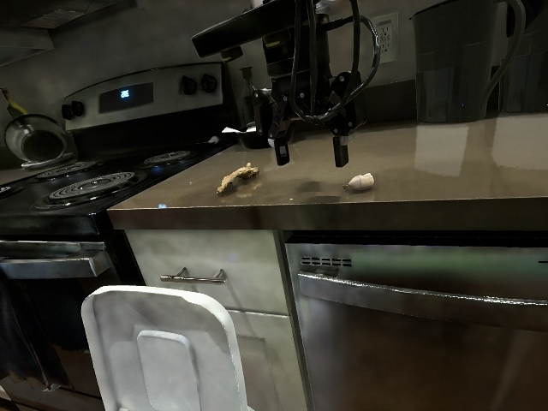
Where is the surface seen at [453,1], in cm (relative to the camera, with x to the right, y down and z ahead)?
(36.8, -41.8, 60.5)

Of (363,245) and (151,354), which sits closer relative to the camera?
(363,245)

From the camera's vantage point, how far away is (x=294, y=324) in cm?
52.3

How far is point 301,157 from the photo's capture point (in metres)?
0.633

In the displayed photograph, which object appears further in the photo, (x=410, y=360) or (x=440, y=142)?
(x=440, y=142)

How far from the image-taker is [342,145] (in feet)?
1.150

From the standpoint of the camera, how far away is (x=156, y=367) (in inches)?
18.31

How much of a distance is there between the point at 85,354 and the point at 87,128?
81.8 centimetres

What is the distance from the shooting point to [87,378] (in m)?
0.755

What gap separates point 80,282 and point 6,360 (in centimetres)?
34.0

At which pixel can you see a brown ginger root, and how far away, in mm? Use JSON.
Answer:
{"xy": [227, 181], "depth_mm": 486}

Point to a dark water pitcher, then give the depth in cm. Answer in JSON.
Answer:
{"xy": [450, 64], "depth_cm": 64.8}

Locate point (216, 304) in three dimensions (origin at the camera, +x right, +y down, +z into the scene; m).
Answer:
(-0.076, 0.131, 0.391)

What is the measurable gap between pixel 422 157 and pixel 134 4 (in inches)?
42.28

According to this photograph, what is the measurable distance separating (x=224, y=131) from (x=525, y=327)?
730 millimetres

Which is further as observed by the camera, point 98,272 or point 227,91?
point 227,91

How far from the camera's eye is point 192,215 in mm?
460

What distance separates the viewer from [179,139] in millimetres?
1060

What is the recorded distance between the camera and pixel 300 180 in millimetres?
488
